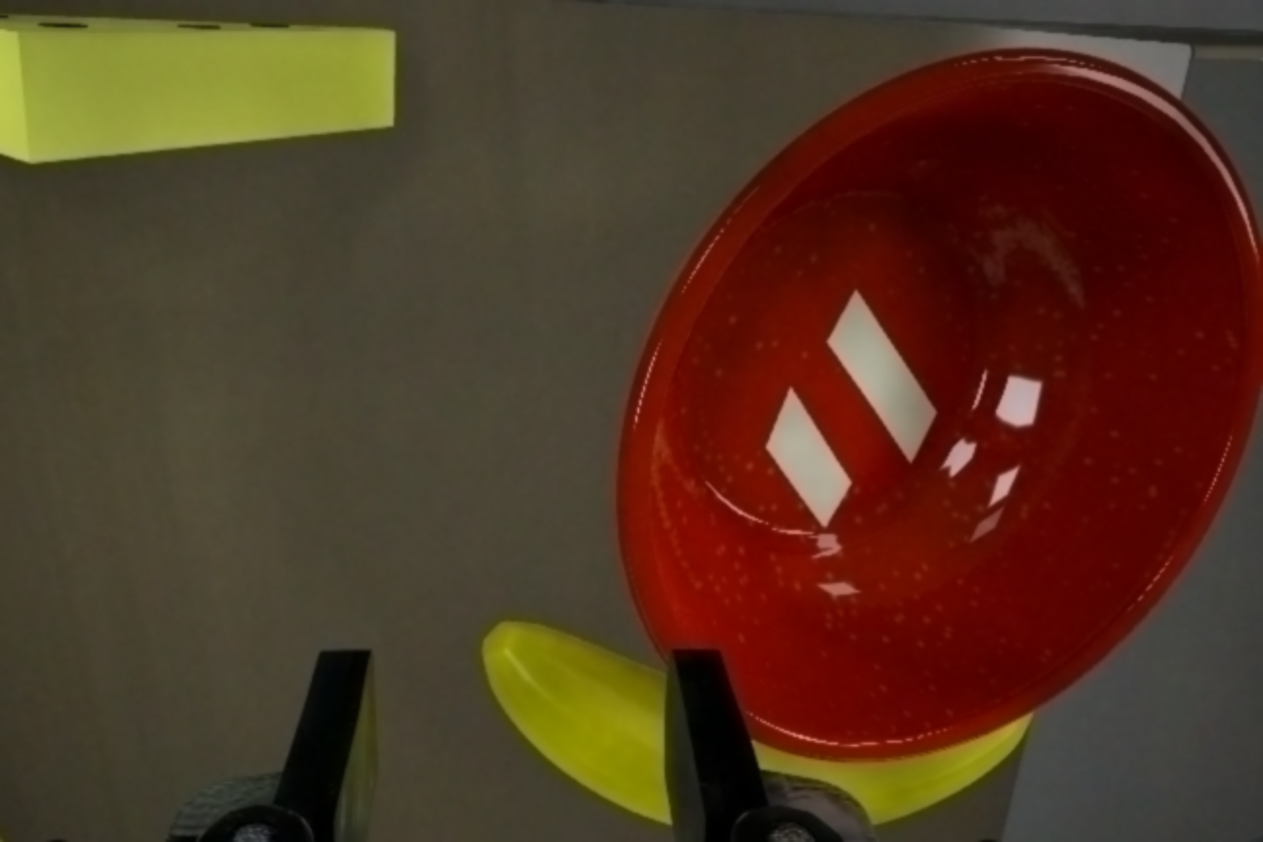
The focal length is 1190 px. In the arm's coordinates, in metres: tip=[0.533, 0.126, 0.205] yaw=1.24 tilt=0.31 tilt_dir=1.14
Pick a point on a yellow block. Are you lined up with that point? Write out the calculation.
Yellow block: pixel (28, 110)
Going straight down, the gripper lands at: (369, 438)
Offset right in the image ≈ -0.057 m
Offset up in the image ≈ 0.080 m
Image right, in the arm's axes = (cos(yaw), sin(yaw)) = (cos(1.24), sin(1.24)) = (0.325, 0.946)
Image up, in the arm's axes = (-sin(yaw), cos(yaw)) = (-0.946, 0.325)
Move = offset right * image right + offset up * image up = -0.057 * (0.325, 0.946) + 0.080 * (-0.946, 0.325) = (-0.094, -0.028) m
Target = tip + move = (0.533, 0.126) + (-0.094, -0.028) = (0.439, 0.098) m
Length of the move = sqrt((-0.094)^2 + (-0.028)^2) = 0.098 m
Lined up (within 0.02 m)? 0.098 >= 0.02, so no
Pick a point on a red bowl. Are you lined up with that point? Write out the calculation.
Red bowl: pixel (1018, 369)
Going straight down, the gripper lands at: (369, 438)
Offset right in the image ≈ 0.169 m
Offset up in the image ≈ 0.002 m
Image right, in the arm's axes = (cos(yaw), sin(yaw)) = (cos(1.24), sin(1.24)) = (0.325, 0.946)
Image up, in the arm's axes = (-sin(yaw), cos(yaw)) = (-0.946, 0.325)
Move = offset right * image right + offset up * image up = 0.169 * (0.325, 0.946) + 0.002 * (-0.946, 0.325) = (0.053, 0.161) m
Target = tip + move = (0.533, 0.126) + (0.053, 0.161) = (0.586, 0.287) m
Length of the move = sqrt(0.053^2 + 0.161^2) = 0.169 m
Lined up (within 0.02 m)? 0.169 >= 0.02, so no
